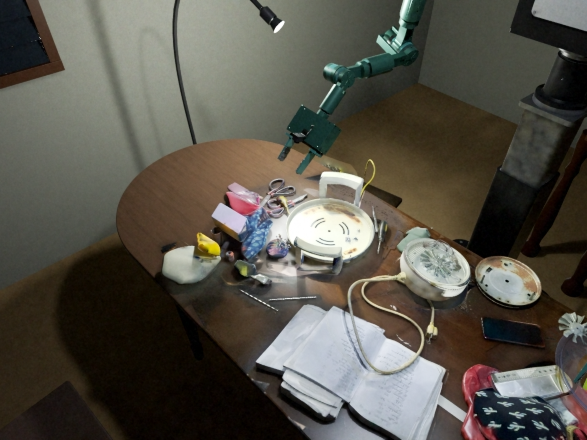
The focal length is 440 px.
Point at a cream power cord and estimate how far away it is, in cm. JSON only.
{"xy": [400, 277], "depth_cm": 125.4}
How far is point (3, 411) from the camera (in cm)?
181.2
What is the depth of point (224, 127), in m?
2.697
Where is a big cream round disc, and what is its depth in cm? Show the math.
Pixel: (298, 223)
Opposite edges: (289, 215), (372, 239)
Span in pixels = √((372 - 289)² + (239 - 215)²) = 86 px
Physical span ≈ 29.1 cm
Distance = focal length · physical span / span in pixels = 440 · 29.1 / 86 = 148.9 cm
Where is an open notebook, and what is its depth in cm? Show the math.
Pixel: (334, 365)
Opposite edges: (282, 329), (435, 409)
Span in pixels = √((435 - 282)² + (409 - 329)²) = 173 px
Physical span ≈ 42.2 cm
Distance = focal length · physical span / span in pixels = 440 · 42.2 / 173 = 107.3 cm
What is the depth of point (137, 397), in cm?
185.3
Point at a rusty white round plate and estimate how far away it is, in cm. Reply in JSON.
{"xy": [514, 294], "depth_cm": 128.0}
